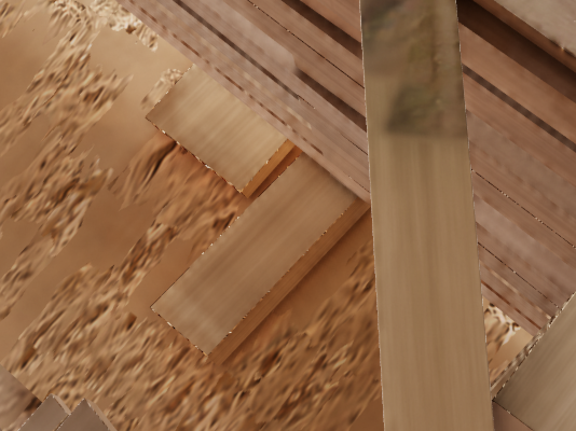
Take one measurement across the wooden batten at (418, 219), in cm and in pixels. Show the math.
True size ≈ 4.8 cm
Edge pixels: (372, 224), (475, 215)
Size in pixels = √((475 - 372)² + (224 - 215)²) = 103 px
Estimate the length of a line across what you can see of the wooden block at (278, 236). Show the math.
True size ≈ 23.2 cm
Edge pixels: (184, 337), (334, 178)
Size in pixels = √((334 - 184)² + (337 - 178)²) = 219 px
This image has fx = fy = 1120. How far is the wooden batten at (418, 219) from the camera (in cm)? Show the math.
Distance = focal length × true size / size in pixels = 1120 × 4.8 / 103 = 52.2 cm
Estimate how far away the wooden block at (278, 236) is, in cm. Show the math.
Distance = focal length × true size / size in pixels = 1120 × 23.2 / 219 = 118.6 cm
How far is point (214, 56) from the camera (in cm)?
114.7
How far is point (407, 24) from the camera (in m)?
0.571
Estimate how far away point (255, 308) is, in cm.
117.8
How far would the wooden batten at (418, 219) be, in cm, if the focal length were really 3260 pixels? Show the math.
Distance = focal length × true size / size in pixels = 3260 × 4.8 / 103 = 151.9 cm
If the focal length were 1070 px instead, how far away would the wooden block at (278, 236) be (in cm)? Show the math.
Distance = focal length × true size / size in pixels = 1070 × 23.2 / 219 = 113.4 cm
